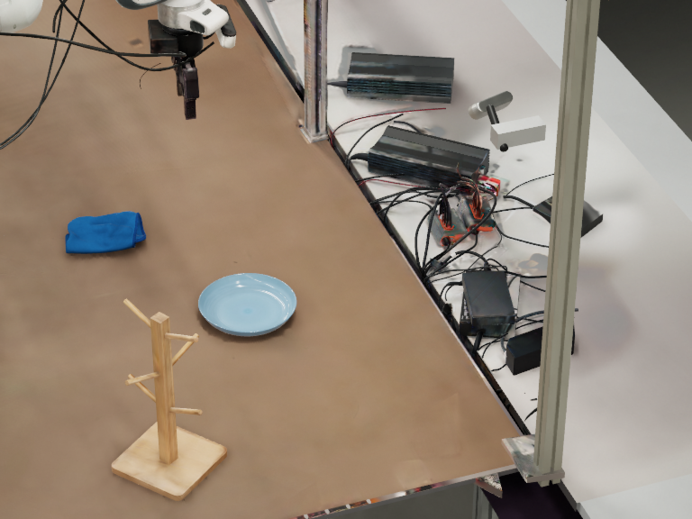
In this image, the depth of the blue cloth at column 118, row 232 is roughly 4.68 metres.
Taking the spot at pixel column 396, row 405 as the reference, the power supply at column 381, row 86 is farther away by 0.89 metres.
From where the picture was taken, the spot at pixel column 30, row 379 is about 4.33 metres away.
The distance from the camera to the spot at pixel column 505, row 490 is 4.24 metres.
The camera is separated from the light wooden mug rack at column 159, row 461 by 4.12 metres.
As the crow flies, the spot at pixel column 30, row 379 to the blue cloth at column 118, row 232 is 0.48 metres.
